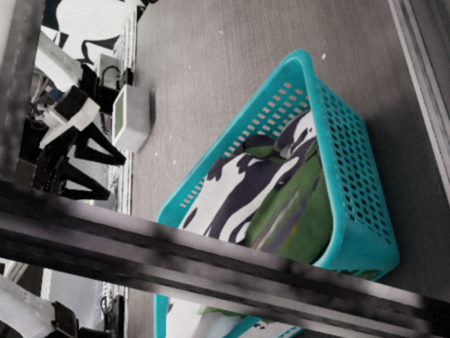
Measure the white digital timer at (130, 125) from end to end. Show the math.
Actual size ≈ 14.1 cm
Edge pixels: (130, 150), (132, 86)
Apparent size = √((132 - 130)² + (150 - 86)²) = 64 px
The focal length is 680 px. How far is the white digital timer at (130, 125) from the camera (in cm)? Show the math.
Depth = focal length · actual size / apparent size = 680 · 14.1 / 64 = 149.8 cm
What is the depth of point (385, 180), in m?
0.688
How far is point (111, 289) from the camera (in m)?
1.350
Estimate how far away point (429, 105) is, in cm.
68.1
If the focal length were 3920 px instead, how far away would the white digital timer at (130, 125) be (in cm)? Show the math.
Depth = focal length · actual size / apparent size = 3920 · 14.1 / 64 = 863.6 cm
